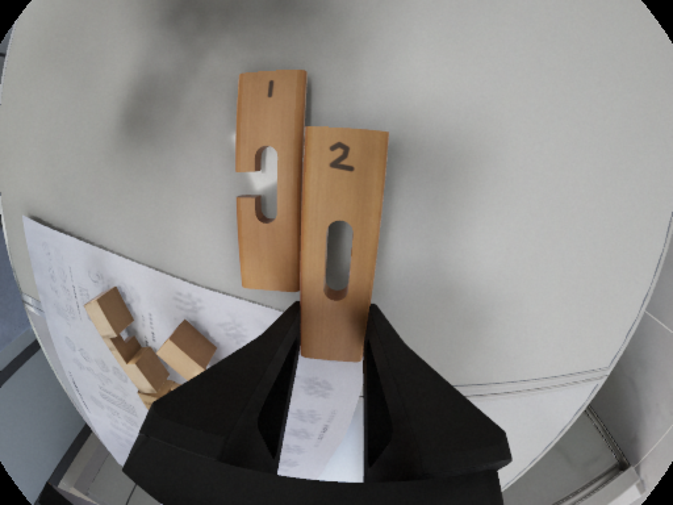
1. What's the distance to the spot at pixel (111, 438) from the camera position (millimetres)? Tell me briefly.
Around 211 mm.
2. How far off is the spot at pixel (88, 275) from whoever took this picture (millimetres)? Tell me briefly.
Roughly 127 mm.
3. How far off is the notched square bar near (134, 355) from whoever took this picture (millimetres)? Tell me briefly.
Maybe 134 mm.
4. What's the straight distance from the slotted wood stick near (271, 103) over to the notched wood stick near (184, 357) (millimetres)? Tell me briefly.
Around 125 mm.
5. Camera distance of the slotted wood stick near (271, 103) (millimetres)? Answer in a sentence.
Its depth is about 91 mm.
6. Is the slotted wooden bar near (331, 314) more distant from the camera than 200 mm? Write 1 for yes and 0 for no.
0
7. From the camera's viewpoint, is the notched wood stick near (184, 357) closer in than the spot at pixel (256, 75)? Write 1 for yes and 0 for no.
0
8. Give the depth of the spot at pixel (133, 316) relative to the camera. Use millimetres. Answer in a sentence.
It's 137 mm away.
